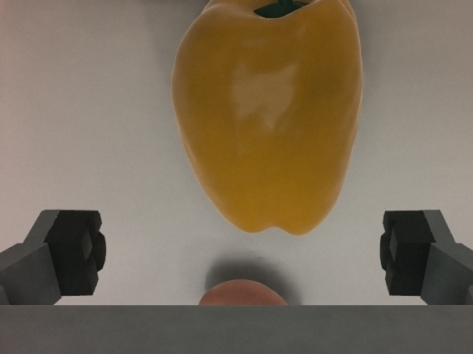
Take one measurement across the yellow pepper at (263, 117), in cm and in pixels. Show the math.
True size ≈ 6.8 cm
Edge pixels: (175, 117), (359, 117)
Size in pixels = 359 − 175 = 184 px
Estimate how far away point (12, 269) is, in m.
0.13
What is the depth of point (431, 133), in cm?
27.9
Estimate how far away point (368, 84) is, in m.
0.27
